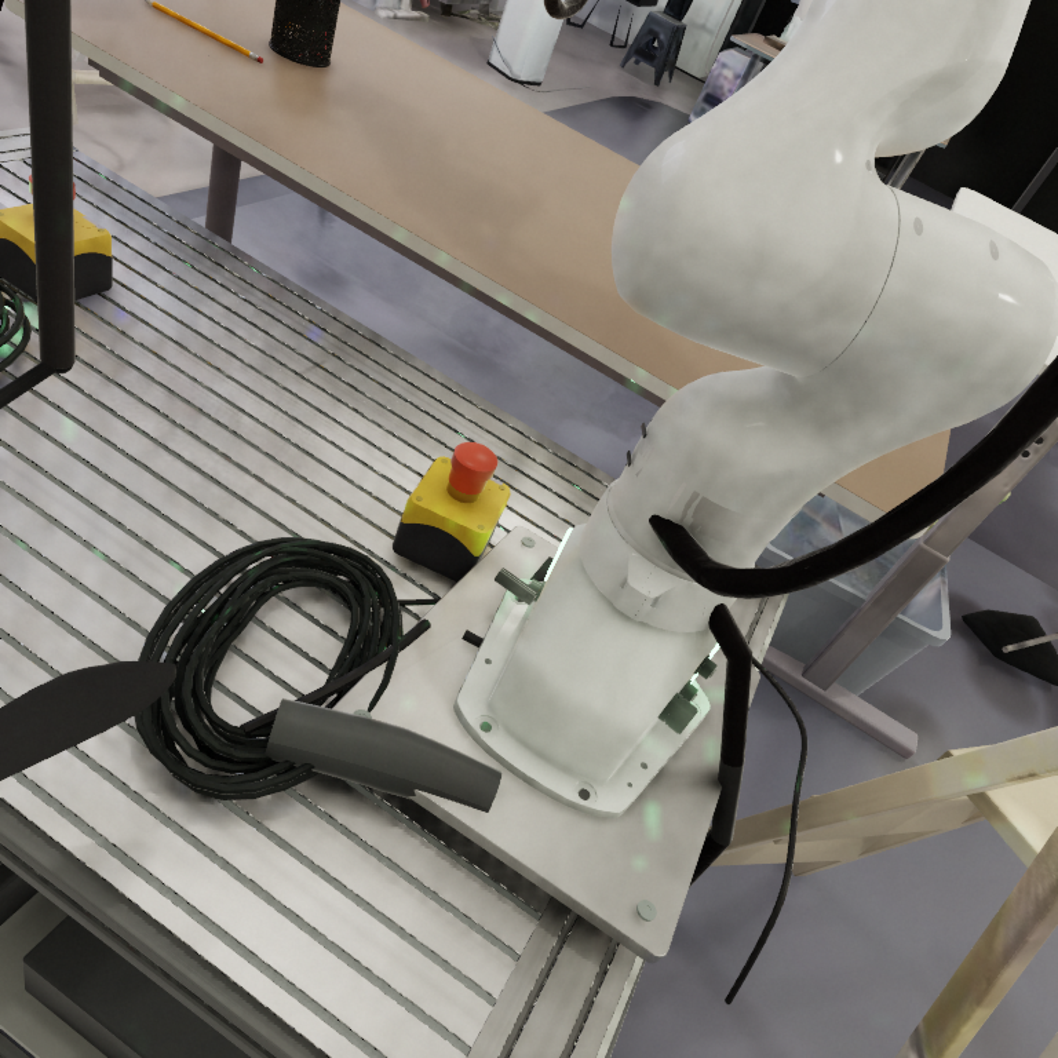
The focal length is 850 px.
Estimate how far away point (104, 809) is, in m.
0.49
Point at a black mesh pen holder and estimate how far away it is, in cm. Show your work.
Pixel: (323, 22)
Edges: (273, 25), (334, 35)
Span in pixels = √((334 − 273)² + (35 − 25)²) = 62 px
True span ≈ 7.9 cm
Distance = focal length × true span ÷ span in pixels = 850 × 7.9 ÷ 62 = 108.3 cm
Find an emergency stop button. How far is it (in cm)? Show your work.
Pixel: (452, 544)
Edges: (426, 567), (483, 445)
Span in pixels = √((483 − 426)² + (567 − 445)²) = 135 px
True span ≈ 11.5 cm
Distance = focal length × true span ÷ span in pixels = 850 × 11.5 ÷ 135 = 72.4 cm
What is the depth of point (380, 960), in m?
0.49
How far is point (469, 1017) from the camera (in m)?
0.48
